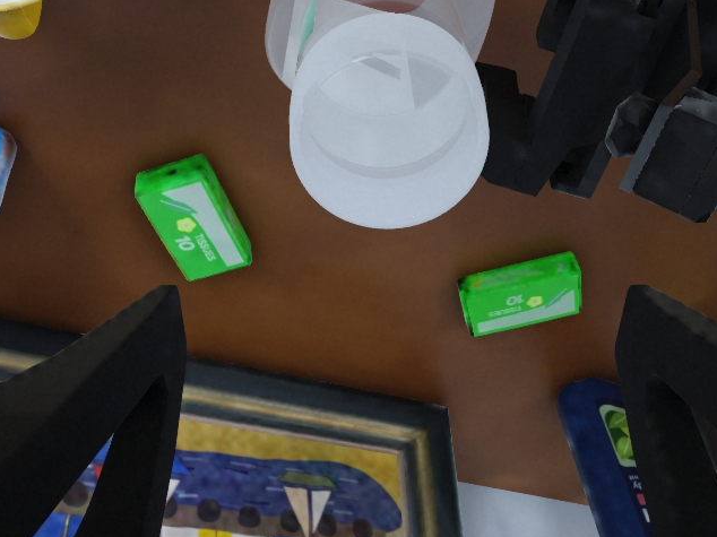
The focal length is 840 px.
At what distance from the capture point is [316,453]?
647mm

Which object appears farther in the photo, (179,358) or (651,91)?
(651,91)

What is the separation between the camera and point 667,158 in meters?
0.210

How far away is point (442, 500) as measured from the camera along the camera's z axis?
65.7 cm

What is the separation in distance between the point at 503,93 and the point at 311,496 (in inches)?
15.72

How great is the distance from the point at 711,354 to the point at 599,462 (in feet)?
1.958

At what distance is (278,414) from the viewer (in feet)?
2.105

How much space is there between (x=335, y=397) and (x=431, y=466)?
95 millimetres

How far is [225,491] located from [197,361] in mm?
97

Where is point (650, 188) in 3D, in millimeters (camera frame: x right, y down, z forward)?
(75, -21, 215)

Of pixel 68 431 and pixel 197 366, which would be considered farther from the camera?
pixel 197 366

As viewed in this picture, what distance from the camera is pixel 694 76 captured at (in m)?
0.230

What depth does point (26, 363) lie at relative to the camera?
0.569 m

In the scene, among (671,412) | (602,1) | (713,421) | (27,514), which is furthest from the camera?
(602,1)

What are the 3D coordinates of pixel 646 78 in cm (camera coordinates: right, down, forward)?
(9.2, -6.0, 26.7)

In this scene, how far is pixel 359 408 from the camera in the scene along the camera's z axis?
0.670m

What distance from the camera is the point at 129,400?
105 mm

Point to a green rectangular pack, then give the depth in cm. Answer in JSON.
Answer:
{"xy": [189, 189], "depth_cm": 49.4}
